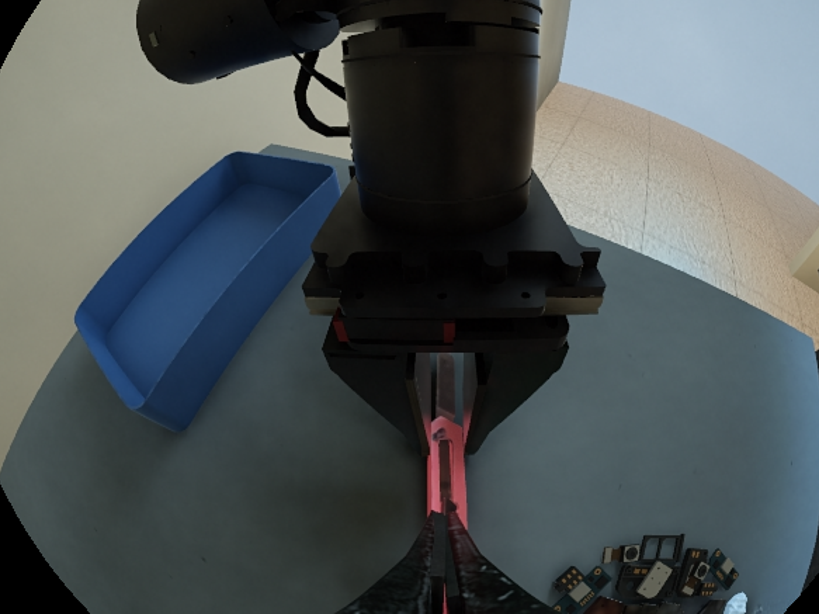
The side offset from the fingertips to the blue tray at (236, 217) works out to 0.170m left.
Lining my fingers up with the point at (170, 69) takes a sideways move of 0.095m left.
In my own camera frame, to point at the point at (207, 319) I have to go up.
